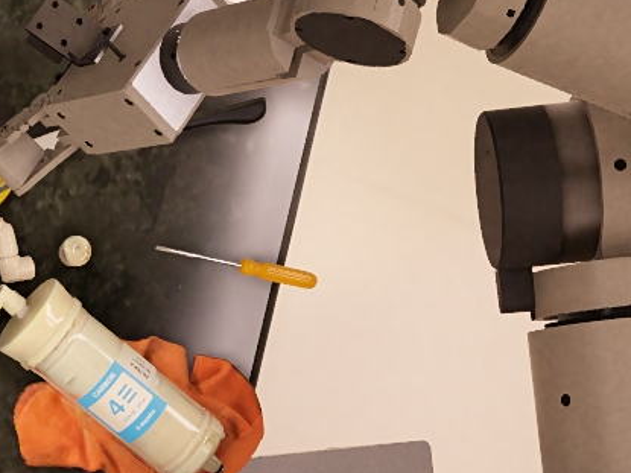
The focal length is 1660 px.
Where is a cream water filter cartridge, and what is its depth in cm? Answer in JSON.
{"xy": [73, 362], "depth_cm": 115.8}
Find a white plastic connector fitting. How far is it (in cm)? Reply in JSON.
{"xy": [11, 266], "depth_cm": 118.8}
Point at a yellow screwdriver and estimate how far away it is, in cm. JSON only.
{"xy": [307, 279], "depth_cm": 129.1}
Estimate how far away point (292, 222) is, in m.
1.31
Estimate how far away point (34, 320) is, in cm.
114.3
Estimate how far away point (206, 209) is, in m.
1.27
